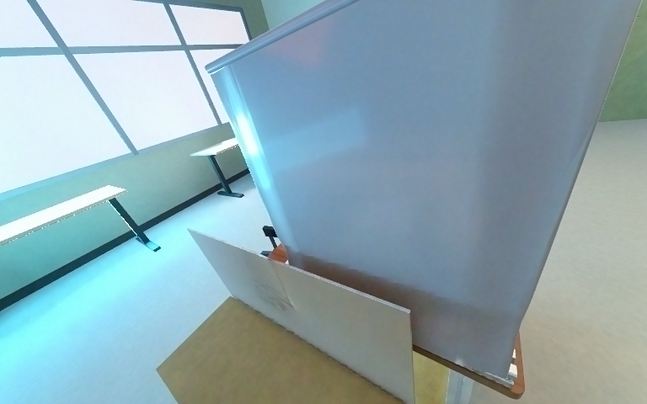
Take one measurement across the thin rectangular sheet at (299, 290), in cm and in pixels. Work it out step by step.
Physical span ≈ 47.8 cm
Edges: (213, 236), (412, 360)
Span in pixels = √((412 − 213)² + (360 − 236)²) = 234 px
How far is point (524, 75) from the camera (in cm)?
13.7
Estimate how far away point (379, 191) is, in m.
0.236
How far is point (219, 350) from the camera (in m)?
0.598
